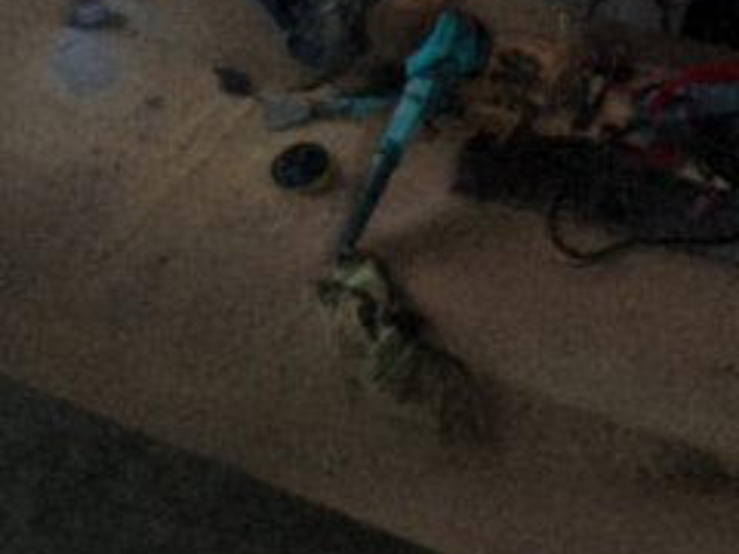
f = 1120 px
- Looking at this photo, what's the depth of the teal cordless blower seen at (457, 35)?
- 1.96 metres
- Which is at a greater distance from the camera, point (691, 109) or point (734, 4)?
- point (734, 4)
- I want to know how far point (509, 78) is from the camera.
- 2.07 metres
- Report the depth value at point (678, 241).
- 1.93 metres
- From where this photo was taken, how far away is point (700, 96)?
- 1.95 metres
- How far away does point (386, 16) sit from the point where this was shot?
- 2.16 metres
